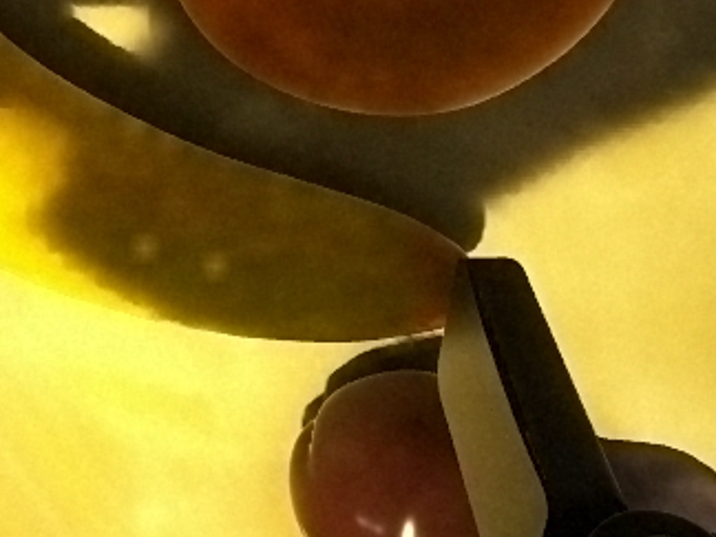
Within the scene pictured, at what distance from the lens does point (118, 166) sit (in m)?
0.192

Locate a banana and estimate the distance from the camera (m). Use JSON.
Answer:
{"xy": [230, 244], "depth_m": 0.203}

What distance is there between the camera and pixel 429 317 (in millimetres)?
229

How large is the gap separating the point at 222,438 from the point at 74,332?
0.173 ft

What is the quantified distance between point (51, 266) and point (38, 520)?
0.132 m

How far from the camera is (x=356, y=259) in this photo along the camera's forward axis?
21.7cm

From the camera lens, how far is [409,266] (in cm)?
22.3

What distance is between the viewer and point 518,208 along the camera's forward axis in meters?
0.252

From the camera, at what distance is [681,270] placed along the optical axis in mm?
272

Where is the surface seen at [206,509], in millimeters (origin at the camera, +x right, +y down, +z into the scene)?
(-42, 65, 306)

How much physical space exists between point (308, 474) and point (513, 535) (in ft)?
0.489

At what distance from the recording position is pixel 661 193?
25.5 centimetres

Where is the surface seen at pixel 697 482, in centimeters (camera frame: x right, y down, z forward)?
(3.1, 2.0, 11.3)

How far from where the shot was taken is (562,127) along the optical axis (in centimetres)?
23.9
